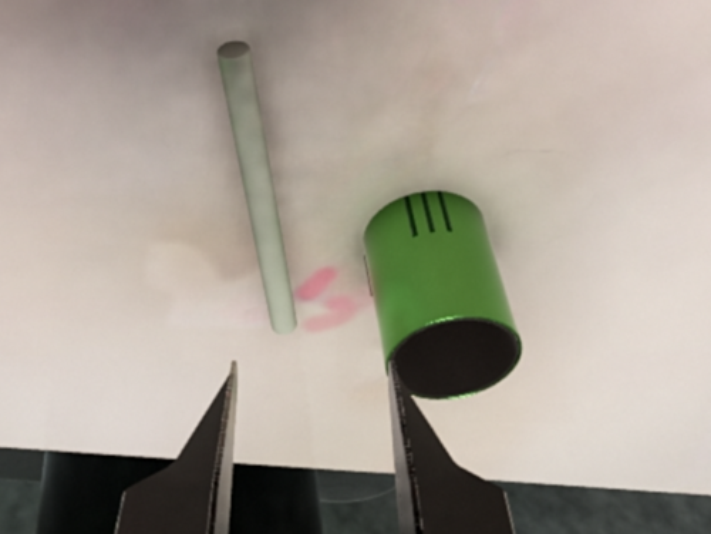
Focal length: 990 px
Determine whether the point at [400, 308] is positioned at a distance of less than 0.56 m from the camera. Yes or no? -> Yes.
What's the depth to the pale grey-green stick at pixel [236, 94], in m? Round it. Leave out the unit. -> 0.23
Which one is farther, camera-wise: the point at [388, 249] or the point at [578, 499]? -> point at [578, 499]
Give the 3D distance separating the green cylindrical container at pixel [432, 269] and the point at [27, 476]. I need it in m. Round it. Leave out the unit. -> 0.58
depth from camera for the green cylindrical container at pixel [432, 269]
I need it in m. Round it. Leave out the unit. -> 0.26
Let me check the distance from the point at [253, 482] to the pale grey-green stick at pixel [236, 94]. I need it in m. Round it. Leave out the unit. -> 0.23
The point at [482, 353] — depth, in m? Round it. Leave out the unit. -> 0.27
